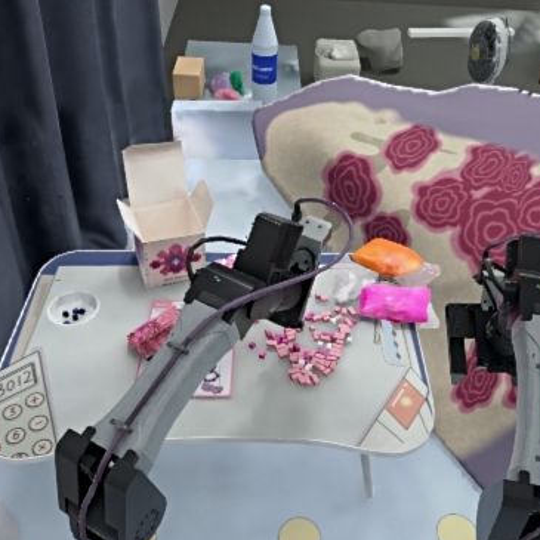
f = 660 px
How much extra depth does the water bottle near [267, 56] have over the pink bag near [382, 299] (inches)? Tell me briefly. Estimated 31.9 in.
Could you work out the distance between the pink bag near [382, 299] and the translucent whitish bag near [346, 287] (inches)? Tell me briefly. About 2.6 in.
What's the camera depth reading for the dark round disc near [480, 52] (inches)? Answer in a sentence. The camera is 93.9 in from the dark round disc near [480, 52].
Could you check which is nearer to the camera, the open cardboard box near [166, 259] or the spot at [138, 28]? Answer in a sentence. The open cardboard box near [166, 259] is closer.
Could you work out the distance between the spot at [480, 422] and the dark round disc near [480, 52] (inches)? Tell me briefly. About 65.6 in.
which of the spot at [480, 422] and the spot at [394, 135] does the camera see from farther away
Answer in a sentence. The spot at [394, 135] is further away.
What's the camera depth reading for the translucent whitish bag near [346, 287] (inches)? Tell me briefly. Around 43.7 in.
